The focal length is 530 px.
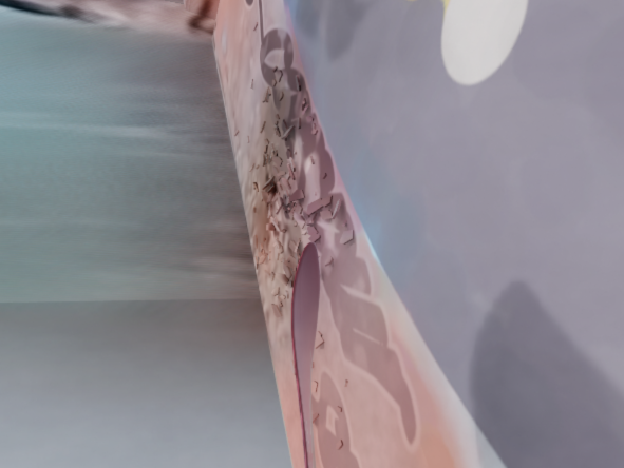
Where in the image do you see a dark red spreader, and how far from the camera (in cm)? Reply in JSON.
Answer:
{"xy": [305, 329], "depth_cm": 21.1}

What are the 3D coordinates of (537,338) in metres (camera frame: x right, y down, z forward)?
(0.106, 0.049, 0.247)

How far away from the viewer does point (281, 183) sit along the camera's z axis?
591mm

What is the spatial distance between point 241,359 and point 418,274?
1.059ft

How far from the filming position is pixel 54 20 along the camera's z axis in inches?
34.76

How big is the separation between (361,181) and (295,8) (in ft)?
0.841

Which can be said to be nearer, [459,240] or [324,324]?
[459,240]

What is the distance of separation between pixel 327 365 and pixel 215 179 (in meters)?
0.393

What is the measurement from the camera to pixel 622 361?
208 mm

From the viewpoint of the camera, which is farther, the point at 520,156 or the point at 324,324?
the point at 324,324

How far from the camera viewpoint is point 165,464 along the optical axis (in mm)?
505

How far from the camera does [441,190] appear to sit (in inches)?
12.63

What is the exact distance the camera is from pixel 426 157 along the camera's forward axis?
33.8cm

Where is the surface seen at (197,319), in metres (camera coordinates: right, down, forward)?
(-0.133, 0.101, 0.616)

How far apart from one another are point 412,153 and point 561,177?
12.5 cm

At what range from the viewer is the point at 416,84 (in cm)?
35.1

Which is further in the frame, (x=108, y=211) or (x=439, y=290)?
(x=108, y=211)

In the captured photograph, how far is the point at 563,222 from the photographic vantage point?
23.7cm
